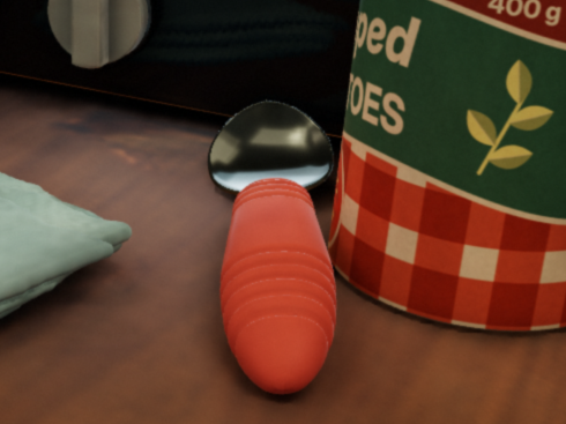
How far is the red-handled spoon at (x=291, y=251) to pixel (x=526, y=346)?
Around 54 mm
How far is pixel (x=347, y=303) to pixel (x=216, y=87)?
Around 106 mm
How far is pixel (x=500, y=198) to pixel (x=233, y=180)?
Around 92 mm
How far is pixel (x=99, y=341) to pixel (x=493, y=97)?
Around 90 mm
Distance of the red-handled spoon at (x=291, y=251) from the lens?
Around 279 mm
How far does the camera sit from pixel (x=500, y=198)?
Around 283 mm
camera to pixel (x=233, y=180) distance pls
Around 356 mm
How far into the scene is pixel (x=526, y=346), counting from the camera?
Around 292 mm
